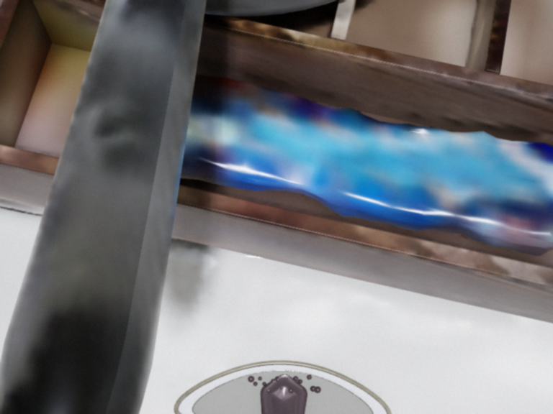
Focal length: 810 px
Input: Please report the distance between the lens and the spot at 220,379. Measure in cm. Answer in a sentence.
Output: In camera coordinates, the spot at 220,379 has a depth of 36.2 centimeters.
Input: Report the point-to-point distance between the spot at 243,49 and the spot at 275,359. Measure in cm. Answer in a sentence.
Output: The vector from the spot at 243,49 to the spot at 275,359 has a length of 13.7 centimeters.
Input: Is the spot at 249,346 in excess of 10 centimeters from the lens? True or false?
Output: True.
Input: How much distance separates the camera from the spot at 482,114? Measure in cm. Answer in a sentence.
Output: The image puts the spot at 482,114 at a depth of 32.6 centimeters.
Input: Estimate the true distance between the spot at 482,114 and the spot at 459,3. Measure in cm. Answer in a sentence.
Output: The distance of the spot at 482,114 from the spot at 459,3 is about 6.8 centimeters.
